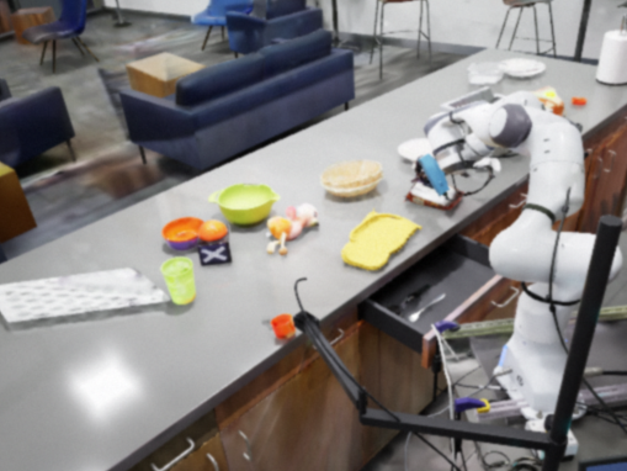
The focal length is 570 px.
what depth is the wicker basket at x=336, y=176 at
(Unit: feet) 7.0
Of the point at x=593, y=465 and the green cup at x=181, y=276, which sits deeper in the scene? green cup at x=181, y=276
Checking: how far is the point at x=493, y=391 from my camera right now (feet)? 4.5
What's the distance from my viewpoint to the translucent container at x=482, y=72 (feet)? 9.3
